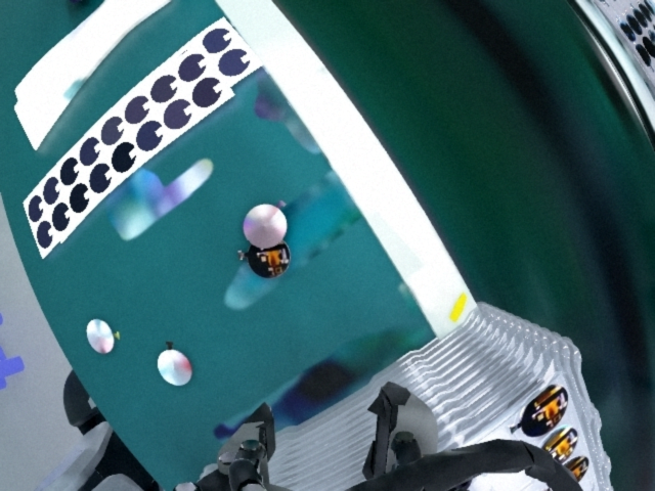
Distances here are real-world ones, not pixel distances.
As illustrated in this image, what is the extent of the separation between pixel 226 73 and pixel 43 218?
1.038 feet

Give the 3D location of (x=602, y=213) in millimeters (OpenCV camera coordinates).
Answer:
(378, -44, 342)

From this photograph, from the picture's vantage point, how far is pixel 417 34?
0.335m

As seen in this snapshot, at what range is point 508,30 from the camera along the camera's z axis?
33.5 centimetres

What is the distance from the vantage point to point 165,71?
32.9cm

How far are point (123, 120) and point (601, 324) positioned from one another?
0.693m

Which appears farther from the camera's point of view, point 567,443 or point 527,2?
point 527,2

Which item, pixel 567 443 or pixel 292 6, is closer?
pixel 567 443

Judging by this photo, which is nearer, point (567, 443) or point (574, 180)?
point (567, 443)

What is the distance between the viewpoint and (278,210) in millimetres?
334

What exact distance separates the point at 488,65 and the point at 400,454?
0.420m

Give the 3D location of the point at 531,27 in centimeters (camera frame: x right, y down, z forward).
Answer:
(29.1, -31.2, 33.5)

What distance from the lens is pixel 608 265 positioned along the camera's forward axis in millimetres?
344

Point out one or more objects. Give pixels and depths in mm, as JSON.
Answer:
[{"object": "round disc", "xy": [260, 227], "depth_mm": 333}, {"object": "white sticker sheet", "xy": [179, 82], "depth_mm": 329}, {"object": "white paper", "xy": [74, 71], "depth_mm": 322}]

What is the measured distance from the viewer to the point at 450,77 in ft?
1.106

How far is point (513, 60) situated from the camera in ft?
1.103

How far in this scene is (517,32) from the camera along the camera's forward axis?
13.19 inches

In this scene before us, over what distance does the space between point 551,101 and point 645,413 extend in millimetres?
590
